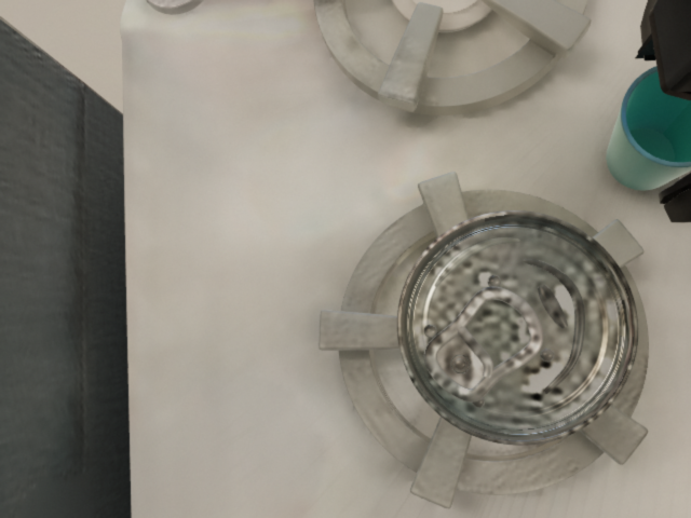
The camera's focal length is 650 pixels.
The surface at (309, 119) has a depth from the camera of 321 mm.
Judging by eye, the surface at (690, 236) is 280 mm from the camera.
Judging by eye, the surface at (557, 97) is 300 mm from the camera.
In camera coordinates, the surface at (473, 130) has a depth of 305 mm.
The distance between the lens and the surface at (148, 204) is 330 mm.
The surface at (501, 33) is at a depth of 307 mm.
In this image, the depth of the surface at (49, 389) is roughly 349 mm.
